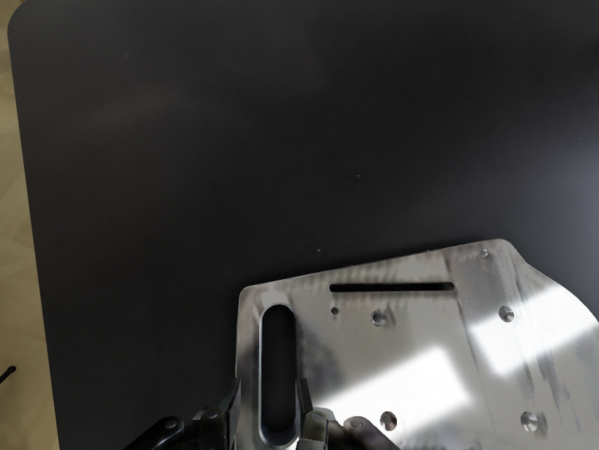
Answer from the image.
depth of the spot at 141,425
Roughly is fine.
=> 19 centimetres
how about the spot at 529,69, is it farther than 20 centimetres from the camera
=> yes
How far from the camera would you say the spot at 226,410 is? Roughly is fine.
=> 14 centimetres
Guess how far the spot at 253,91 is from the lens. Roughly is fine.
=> 27 centimetres
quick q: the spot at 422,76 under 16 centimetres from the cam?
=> no
